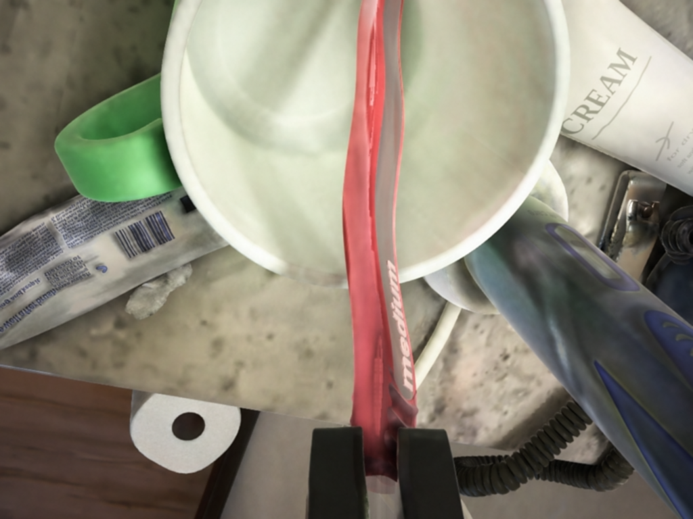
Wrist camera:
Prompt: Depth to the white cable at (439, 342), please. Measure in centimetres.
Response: I'd estimate 25.6 cm.

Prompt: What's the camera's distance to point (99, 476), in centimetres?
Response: It's roughly 129.0 cm from the lens.

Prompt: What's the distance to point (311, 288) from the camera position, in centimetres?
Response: It's roughly 24.2 cm from the lens.

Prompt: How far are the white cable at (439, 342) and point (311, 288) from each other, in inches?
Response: Approximately 2.0 in.

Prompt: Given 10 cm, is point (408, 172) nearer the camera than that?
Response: nope

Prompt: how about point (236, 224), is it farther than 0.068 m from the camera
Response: yep

